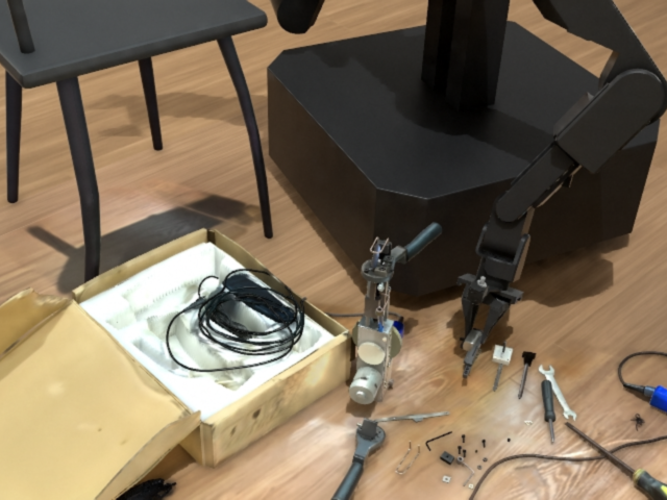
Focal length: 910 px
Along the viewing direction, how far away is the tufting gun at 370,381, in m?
Roughly 1.41 meters from the viewpoint.

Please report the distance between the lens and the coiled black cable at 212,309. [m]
It's roughly 1.50 meters from the lens.

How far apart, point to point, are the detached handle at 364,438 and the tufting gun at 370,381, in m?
Somewhere around 0.09 meters.

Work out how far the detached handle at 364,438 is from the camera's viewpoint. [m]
Looks like 1.39 meters.

